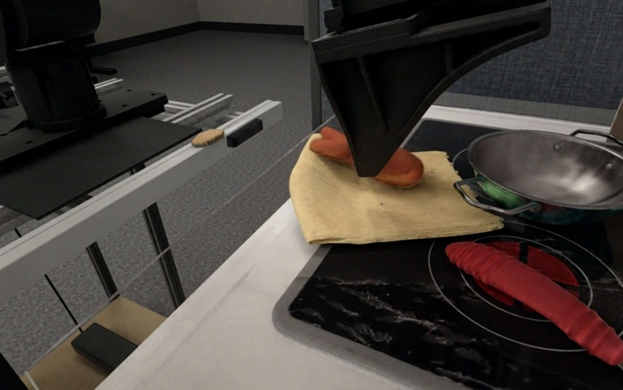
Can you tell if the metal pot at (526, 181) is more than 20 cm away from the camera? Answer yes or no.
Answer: Yes
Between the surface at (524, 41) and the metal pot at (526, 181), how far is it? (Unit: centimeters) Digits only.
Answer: 14.8
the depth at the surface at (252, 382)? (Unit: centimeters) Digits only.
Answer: 15.6
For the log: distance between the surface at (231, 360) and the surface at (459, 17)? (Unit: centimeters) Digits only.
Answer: 22.0
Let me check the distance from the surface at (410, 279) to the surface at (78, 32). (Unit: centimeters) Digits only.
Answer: 34.0
